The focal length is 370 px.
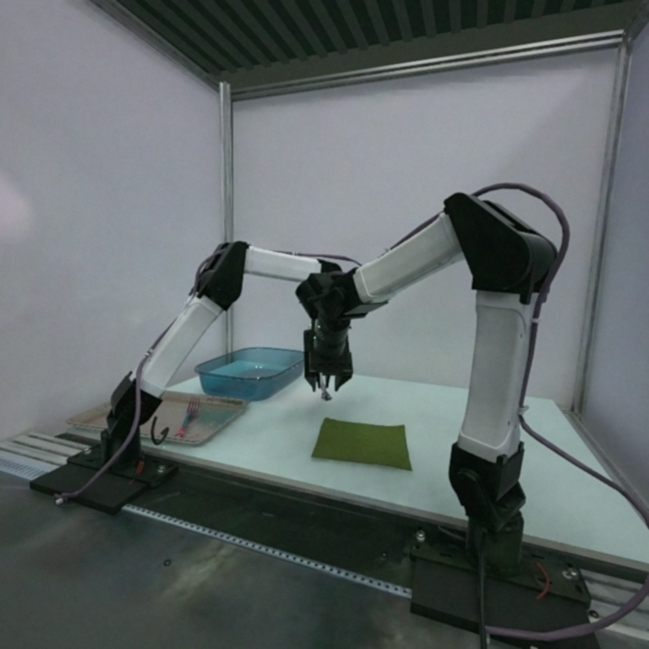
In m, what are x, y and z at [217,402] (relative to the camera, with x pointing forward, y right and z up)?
(1.012, -0.291, -0.212)

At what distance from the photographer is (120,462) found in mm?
643

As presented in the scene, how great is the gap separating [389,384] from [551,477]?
0.595 metres

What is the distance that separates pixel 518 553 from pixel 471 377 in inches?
8.47

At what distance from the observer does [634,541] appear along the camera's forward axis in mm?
531

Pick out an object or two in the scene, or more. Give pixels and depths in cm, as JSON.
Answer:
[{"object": "clear blue basin", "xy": [240, 378], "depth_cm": 99.3}, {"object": "green napkin", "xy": [352, 439], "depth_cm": 82.5}]

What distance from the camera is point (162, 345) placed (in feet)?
2.182

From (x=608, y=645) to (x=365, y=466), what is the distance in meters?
0.397

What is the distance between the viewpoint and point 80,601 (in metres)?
0.411

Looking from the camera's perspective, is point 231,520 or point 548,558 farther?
point 231,520

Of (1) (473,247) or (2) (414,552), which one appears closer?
(1) (473,247)

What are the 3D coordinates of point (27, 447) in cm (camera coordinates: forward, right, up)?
(74.8, -59.7, -24.7)

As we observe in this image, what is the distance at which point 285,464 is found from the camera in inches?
28.03

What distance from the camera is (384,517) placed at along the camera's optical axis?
1.950 ft

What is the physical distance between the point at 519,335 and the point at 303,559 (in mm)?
382

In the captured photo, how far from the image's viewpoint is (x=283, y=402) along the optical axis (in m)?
1.042

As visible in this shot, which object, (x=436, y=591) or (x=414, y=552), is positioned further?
(x=414, y=552)

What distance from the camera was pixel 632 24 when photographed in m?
0.895
